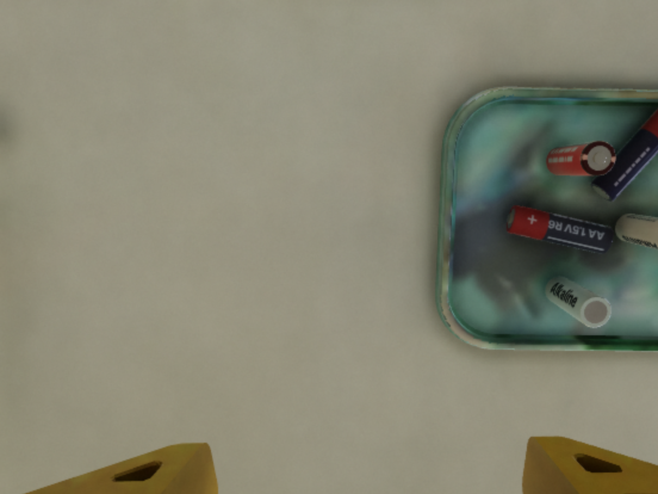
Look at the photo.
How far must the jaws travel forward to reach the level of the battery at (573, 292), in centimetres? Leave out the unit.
14.5
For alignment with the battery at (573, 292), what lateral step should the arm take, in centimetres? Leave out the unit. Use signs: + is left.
-8.9
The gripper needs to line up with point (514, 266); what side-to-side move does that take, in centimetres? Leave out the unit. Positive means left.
-7.1
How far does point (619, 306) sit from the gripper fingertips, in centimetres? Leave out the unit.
22.7
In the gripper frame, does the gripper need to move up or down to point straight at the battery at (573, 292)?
down
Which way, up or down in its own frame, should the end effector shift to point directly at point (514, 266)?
down
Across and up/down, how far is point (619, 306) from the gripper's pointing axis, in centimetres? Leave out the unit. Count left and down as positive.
[-12.5, 7.7]
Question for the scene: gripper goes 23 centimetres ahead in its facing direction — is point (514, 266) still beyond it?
No
